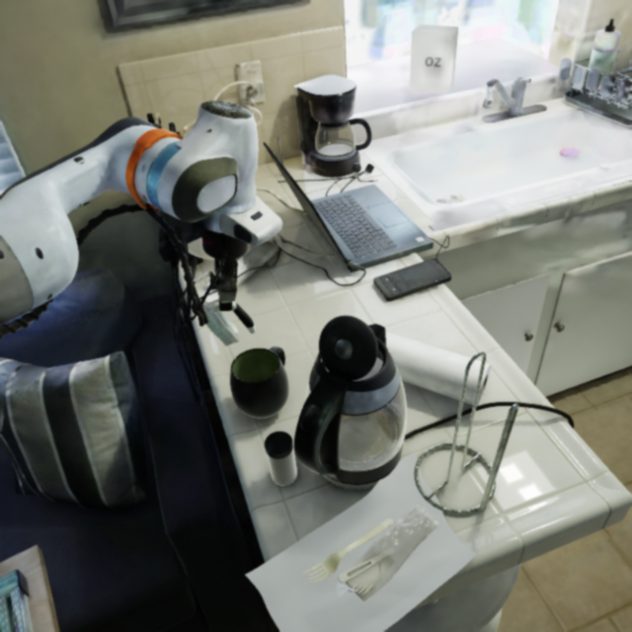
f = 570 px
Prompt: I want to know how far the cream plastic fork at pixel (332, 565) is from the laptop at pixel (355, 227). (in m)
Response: 0.87 m

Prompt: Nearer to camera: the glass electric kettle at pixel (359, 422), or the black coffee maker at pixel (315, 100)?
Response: The glass electric kettle

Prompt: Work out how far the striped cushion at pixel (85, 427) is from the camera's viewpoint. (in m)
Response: 1.36 m

